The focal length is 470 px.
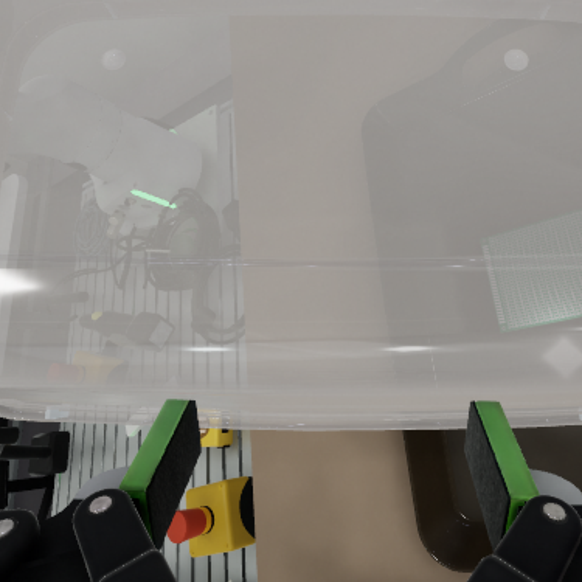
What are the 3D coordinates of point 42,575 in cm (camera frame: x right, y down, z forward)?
(-5.1, 6.0, 10.8)

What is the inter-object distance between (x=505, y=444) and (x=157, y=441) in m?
0.093

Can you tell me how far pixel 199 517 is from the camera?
57.3 cm

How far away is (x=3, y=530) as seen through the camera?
0.353ft

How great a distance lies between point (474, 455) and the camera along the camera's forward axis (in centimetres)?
13.8

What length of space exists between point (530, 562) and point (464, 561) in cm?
27.2

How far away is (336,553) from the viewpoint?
405 millimetres

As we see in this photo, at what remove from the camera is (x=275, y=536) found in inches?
17.55

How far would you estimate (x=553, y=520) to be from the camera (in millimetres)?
97

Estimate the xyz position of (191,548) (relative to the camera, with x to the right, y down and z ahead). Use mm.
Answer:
(-114, 312, 602)

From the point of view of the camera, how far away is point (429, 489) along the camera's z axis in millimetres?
347

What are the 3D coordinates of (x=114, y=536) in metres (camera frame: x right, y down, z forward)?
(-0.035, 0.051, 0.104)

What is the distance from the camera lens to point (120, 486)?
11.9 centimetres

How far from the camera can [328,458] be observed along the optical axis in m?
0.428

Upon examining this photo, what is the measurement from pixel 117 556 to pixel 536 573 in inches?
3.22
